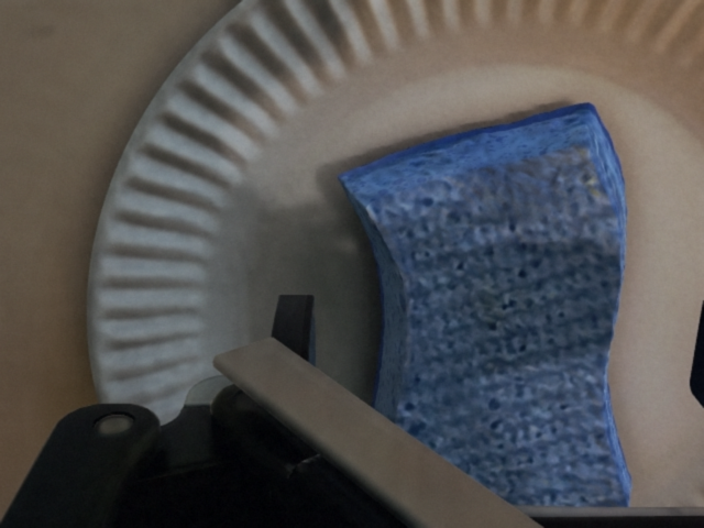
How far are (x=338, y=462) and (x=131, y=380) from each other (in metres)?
0.146

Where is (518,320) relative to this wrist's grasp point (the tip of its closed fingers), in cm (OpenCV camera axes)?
(1.2, 0.2, 3.8)

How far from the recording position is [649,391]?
0.239 metres

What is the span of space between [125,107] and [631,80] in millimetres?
130

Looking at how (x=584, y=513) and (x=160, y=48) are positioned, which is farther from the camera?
(x=160, y=48)

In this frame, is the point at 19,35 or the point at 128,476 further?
the point at 19,35

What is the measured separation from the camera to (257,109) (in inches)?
8.01

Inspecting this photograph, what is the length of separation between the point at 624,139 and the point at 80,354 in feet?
0.536

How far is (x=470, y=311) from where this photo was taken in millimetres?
208

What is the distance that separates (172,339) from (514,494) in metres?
0.103

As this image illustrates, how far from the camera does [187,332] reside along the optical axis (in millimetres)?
225

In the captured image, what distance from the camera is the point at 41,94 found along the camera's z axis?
0.215 metres

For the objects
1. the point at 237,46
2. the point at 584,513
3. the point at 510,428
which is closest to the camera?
the point at 584,513

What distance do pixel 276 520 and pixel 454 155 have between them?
0.349ft

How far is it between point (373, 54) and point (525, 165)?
46mm

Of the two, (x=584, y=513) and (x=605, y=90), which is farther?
(x=605, y=90)

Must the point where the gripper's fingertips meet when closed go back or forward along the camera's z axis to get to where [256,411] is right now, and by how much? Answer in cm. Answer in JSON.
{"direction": "back", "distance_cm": 5.9}

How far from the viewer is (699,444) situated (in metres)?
0.245

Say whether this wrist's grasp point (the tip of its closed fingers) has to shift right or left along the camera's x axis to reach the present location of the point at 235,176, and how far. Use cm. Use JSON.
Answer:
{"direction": "left", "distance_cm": 6.0}

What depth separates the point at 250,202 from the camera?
0.715 feet

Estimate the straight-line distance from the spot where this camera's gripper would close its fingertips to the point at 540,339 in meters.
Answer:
0.045

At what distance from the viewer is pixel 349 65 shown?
0.202 meters

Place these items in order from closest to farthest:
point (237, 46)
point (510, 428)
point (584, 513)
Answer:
point (584, 513) < point (237, 46) < point (510, 428)

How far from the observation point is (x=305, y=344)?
0.447 ft

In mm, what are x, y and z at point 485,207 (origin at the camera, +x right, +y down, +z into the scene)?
(32, -13, 195)

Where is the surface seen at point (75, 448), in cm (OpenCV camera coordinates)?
(-3.5, 2.3, 10.4)

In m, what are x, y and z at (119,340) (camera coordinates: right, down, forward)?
(-0.061, 0.020, 0.217)
